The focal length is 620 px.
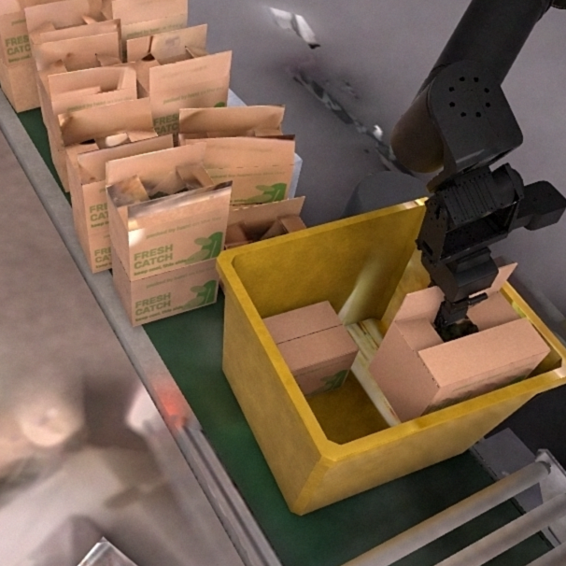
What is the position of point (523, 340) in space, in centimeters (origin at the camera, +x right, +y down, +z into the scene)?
(31.4, 7.9, 86.1)

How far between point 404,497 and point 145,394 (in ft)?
1.595

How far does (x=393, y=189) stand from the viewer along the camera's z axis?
1.844 meters

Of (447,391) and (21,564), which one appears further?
(21,564)

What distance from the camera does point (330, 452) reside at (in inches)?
29.35

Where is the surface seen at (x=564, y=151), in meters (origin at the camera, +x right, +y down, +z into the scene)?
(1.011, -0.467, 2.450)

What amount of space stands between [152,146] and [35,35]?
1.578 ft

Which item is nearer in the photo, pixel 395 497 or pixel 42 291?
pixel 395 497

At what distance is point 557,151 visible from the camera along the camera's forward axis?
8.018 feet

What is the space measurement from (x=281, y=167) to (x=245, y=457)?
0.537 metres

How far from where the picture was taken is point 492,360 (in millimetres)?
830

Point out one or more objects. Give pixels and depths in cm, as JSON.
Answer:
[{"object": "metal roller", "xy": [468, 561], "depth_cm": 81.4}, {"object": "carton", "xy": [188, 217], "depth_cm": 101.1}]

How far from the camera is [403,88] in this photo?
8.465 feet

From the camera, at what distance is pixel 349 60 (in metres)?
2.662

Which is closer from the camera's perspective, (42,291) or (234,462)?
(234,462)

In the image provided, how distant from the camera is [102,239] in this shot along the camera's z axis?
117.9 cm

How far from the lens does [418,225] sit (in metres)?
1.083

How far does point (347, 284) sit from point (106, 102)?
0.611 meters
